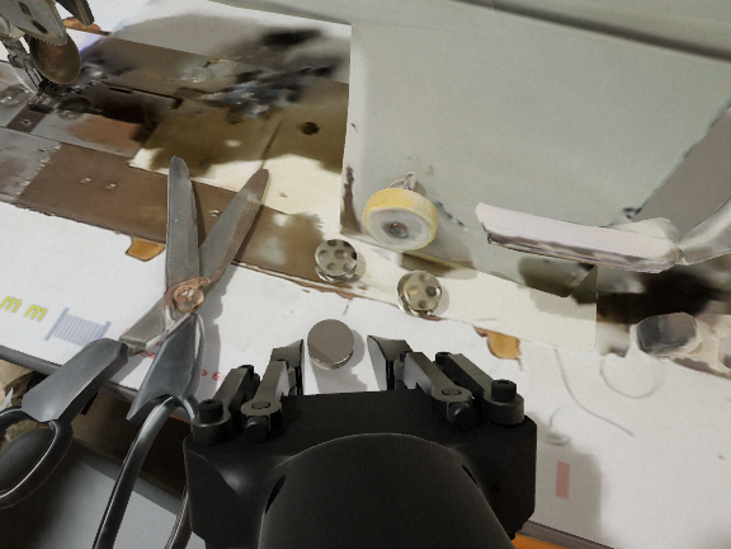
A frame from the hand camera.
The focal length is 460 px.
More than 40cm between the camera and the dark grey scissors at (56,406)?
no
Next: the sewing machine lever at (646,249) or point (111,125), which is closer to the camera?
sewing machine lever at (646,249)
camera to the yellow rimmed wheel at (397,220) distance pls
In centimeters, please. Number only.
22.1
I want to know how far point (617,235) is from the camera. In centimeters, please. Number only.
20.3
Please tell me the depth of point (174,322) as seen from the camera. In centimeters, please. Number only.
23.5
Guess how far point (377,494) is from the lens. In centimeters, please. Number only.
7.4
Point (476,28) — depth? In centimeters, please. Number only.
16.6
